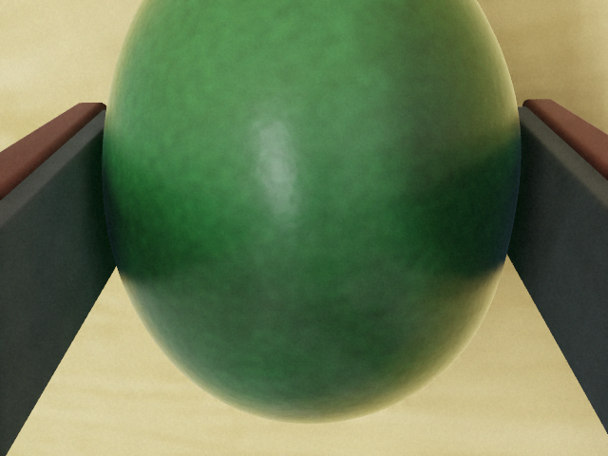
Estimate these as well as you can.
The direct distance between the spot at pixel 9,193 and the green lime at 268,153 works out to 2.7 cm.
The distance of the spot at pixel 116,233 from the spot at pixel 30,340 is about 1.9 cm.
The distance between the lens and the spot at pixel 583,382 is 7.2 cm.
